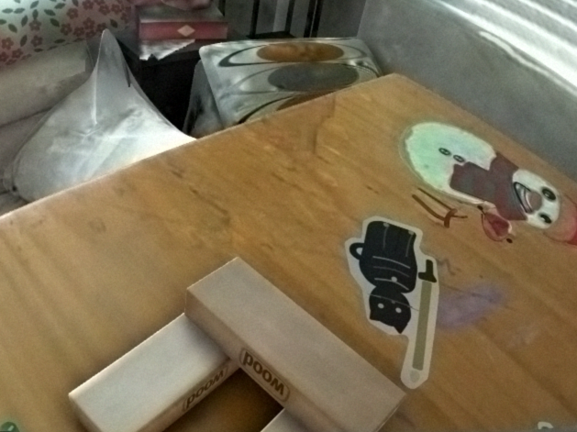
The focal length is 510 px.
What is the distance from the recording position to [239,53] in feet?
3.907

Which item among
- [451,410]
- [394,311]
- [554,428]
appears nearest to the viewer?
[554,428]

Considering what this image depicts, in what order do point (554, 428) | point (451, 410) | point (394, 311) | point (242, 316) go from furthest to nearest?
point (394, 311) → point (451, 410) → point (242, 316) → point (554, 428)

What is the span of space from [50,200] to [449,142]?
0.837 ft

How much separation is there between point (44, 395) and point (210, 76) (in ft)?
3.678

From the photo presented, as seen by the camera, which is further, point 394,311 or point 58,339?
point 394,311

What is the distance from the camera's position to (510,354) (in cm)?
20.9

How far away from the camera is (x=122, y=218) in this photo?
225 mm

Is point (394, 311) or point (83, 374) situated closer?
point (83, 374)

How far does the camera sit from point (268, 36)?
1915mm

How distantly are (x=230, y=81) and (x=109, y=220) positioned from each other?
0.997 meters

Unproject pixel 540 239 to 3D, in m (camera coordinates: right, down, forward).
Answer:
(0.149, 0.013, 0.278)

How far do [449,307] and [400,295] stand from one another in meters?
0.024

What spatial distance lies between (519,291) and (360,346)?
10.0 cm

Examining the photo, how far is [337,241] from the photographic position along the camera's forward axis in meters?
0.242

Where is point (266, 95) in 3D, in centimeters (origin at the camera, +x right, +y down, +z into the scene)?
(-4.6, -27.6, 116.6)

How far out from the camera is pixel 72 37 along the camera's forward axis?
1.059 metres

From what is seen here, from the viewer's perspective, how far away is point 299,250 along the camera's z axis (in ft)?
0.761

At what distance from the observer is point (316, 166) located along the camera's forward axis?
0.286m

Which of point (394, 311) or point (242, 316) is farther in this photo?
point (394, 311)

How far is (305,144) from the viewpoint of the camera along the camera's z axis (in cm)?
30.2

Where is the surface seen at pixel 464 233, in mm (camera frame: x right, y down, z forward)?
(95, 9, 267)

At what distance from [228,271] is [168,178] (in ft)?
0.320
